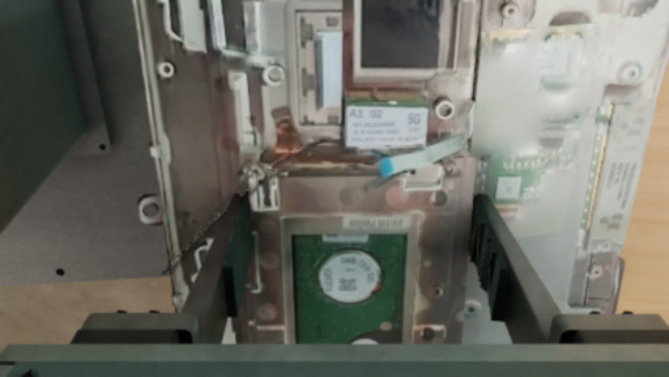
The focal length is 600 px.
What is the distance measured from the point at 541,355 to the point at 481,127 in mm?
108

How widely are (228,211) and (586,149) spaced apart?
0.133 metres

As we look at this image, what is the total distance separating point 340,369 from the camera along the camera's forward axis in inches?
4.85

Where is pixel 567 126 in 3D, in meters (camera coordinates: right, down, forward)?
(0.085, -0.023, 0.218)

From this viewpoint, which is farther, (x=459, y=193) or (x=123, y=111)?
(x=123, y=111)

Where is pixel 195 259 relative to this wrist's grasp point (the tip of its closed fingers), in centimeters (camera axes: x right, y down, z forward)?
(-6.6, 1.8, 1.9)

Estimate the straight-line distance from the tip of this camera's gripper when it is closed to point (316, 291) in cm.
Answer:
3.4

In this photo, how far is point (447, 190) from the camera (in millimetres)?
212

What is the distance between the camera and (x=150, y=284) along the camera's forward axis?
1216 millimetres

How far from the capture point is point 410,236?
0.223m

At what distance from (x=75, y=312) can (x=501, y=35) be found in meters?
1.230

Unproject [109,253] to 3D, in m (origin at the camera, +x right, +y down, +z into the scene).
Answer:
(-0.256, 0.074, 0.682)

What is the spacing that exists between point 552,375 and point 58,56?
0.529 m

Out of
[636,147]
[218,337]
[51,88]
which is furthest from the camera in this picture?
[51,88]

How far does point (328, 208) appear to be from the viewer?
0.215 meters

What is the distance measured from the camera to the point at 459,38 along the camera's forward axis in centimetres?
20.1

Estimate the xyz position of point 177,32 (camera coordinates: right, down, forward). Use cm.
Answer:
(-5.4, -5.4, 20.6)

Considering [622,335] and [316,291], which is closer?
[622,335]

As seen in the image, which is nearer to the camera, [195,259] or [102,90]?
[195,259]

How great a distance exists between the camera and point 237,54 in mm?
203

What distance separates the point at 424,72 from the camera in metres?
0.206

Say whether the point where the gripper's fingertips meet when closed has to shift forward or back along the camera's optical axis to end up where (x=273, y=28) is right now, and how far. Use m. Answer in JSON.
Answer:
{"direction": "back", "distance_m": 0.026}

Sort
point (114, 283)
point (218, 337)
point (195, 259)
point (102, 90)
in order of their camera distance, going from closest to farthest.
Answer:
1. point (218, 337)
2. point (195, 259)
3. point (102, 90)
4. point (114, 283)

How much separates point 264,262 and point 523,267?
3.73 inches

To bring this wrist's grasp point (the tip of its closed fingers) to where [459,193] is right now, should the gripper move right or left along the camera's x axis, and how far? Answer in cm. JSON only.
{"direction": "right", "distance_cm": 3.5}

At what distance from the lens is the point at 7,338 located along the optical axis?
1.259 meters

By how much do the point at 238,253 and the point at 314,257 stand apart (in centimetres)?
4.6
